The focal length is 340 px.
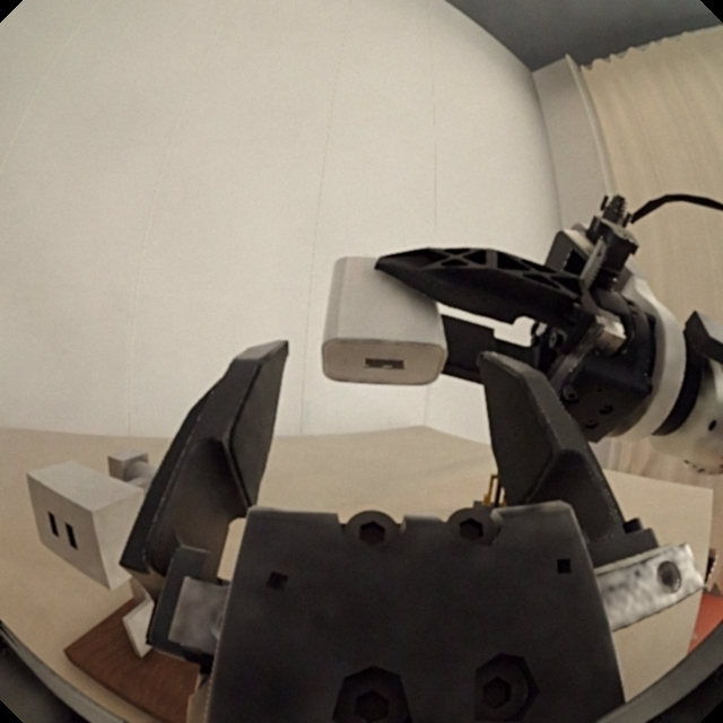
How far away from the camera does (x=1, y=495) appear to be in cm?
21.5

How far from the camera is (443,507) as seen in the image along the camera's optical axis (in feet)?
1.33

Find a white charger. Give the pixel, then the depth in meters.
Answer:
(382, 323), 0.105 meters

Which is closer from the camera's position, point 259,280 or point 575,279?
point 575,279

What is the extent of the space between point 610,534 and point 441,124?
142.7cm

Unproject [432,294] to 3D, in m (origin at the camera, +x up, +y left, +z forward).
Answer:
(0.022, -0.023, 0.110)

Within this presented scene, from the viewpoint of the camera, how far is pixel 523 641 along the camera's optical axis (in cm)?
1.9

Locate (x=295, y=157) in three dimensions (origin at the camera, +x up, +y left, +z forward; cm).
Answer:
(54.7, 17.7, 79.2)

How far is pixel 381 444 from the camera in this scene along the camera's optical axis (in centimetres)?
76.0

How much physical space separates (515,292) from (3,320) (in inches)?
35.26

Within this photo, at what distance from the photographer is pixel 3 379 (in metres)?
0.45

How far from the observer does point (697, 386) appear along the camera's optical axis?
0.289ft

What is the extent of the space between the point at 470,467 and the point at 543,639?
1.997 ft

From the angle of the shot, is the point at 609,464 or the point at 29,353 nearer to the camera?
the point at 29,353

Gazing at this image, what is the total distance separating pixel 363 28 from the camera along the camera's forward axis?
34.49 inches

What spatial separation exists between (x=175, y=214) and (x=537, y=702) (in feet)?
2.79

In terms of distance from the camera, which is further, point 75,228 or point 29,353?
point 75,228

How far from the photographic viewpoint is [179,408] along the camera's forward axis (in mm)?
679
